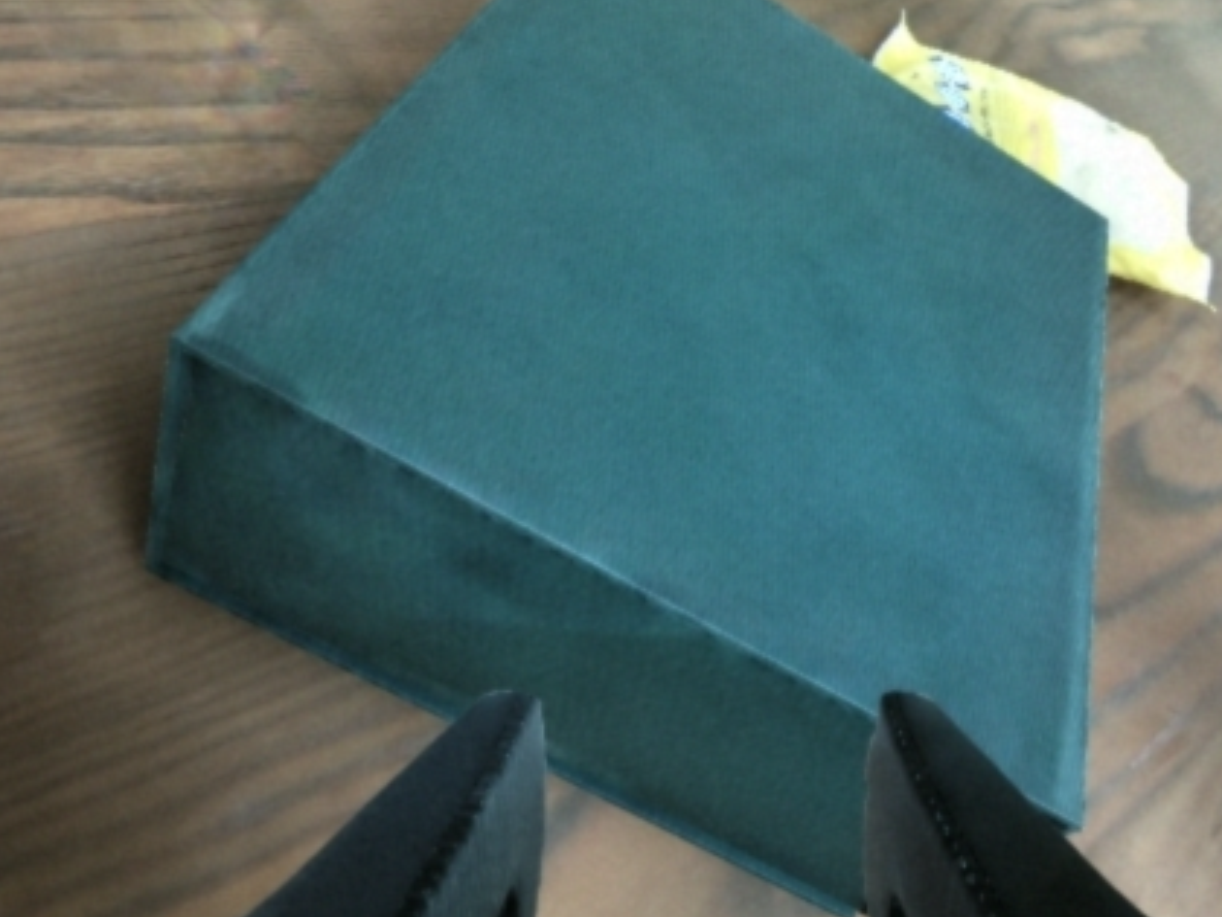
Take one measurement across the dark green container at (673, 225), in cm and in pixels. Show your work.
Real span ~ 18.2 cm
Edge pixels: (305, 195), (1093, 589)
Apparent span = sqrt((1093 - 305)**2 + (589 - 195)**2) = 881 px
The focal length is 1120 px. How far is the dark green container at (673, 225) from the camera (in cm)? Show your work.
Depth = focal length * real span / apparent span = 1120 * 18.2 / 881 = 23.1 cm
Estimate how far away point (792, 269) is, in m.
0.263
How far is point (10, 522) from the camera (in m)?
0.231
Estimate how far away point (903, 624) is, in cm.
21.8
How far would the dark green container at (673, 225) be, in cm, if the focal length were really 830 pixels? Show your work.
Depth = focal length * real span / apparent span = 830 * 18.2 / 881 = 17.1 cm
